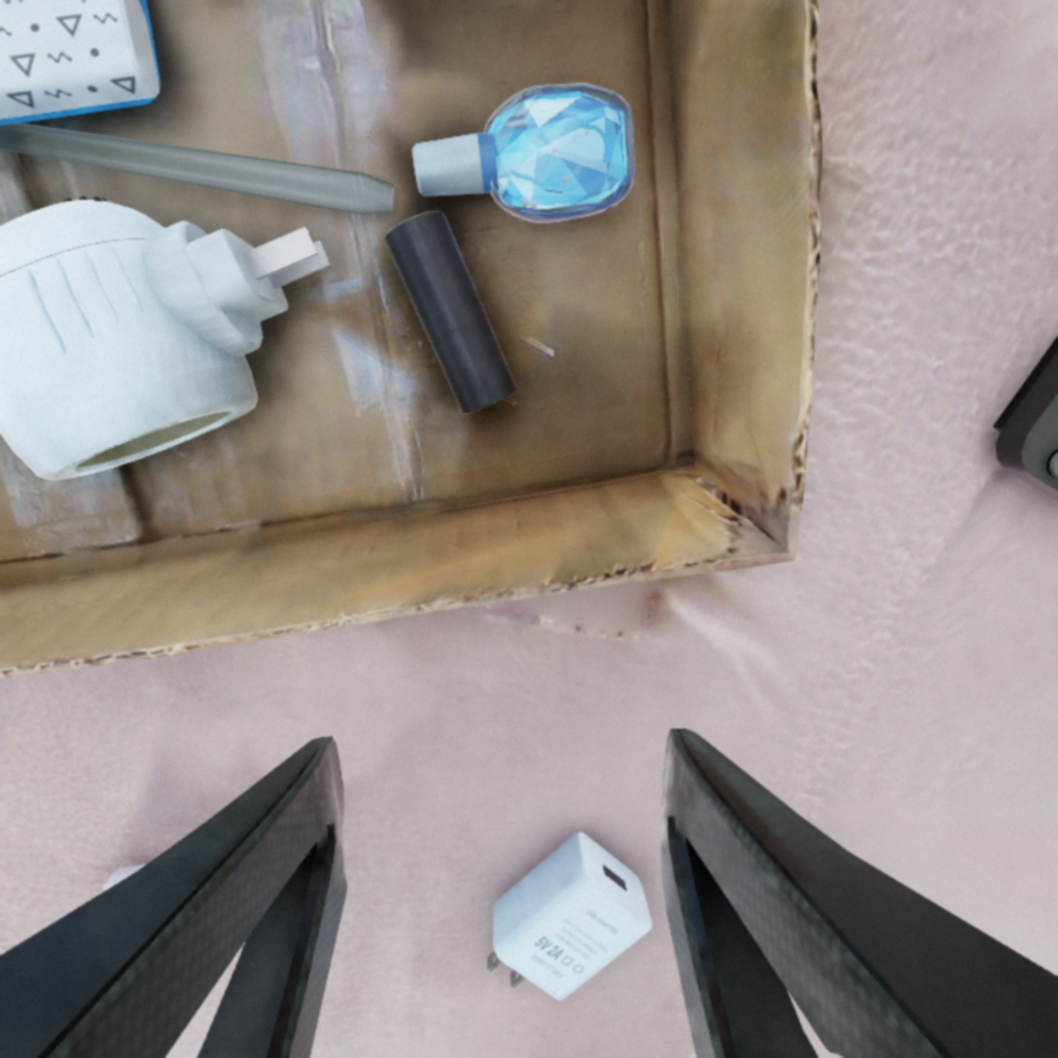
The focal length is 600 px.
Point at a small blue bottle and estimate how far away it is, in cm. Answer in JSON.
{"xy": [528, 167], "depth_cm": 15.5}
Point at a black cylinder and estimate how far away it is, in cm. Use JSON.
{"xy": [462, 309], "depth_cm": 16.1}
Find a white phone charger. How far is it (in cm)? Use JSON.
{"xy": [598, 923], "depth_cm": 21.7}
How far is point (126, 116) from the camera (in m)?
0.160
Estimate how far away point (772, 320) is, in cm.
13.4
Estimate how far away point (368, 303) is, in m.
0.176
